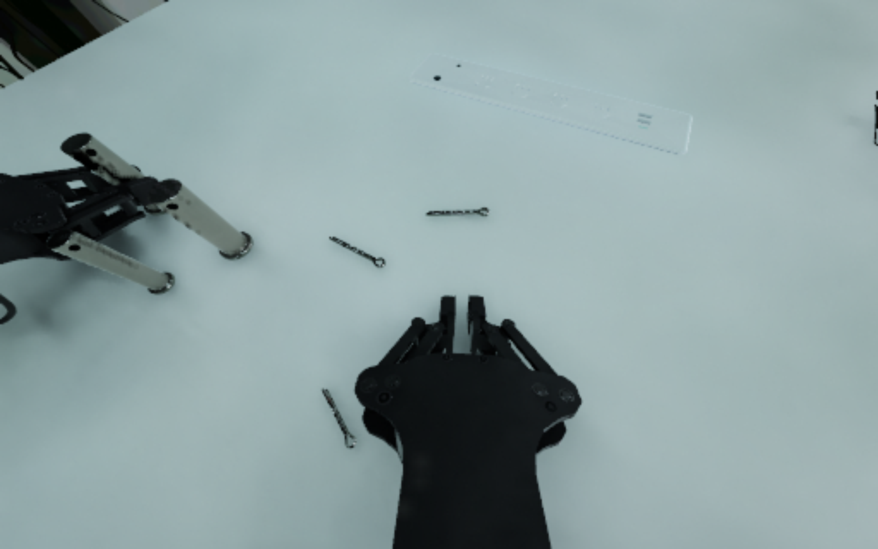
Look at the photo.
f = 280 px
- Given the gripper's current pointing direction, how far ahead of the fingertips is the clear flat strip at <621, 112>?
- Something like 0.190 meters.
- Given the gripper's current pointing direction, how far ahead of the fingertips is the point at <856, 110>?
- Something like 0.197 meters.
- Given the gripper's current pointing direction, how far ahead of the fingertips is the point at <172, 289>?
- Something like 0.019 meters.
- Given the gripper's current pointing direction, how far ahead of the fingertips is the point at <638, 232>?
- Something like 0.069 meters.
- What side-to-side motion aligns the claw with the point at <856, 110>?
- Estimate: 0.387 meters right.
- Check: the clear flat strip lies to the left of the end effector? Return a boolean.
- false
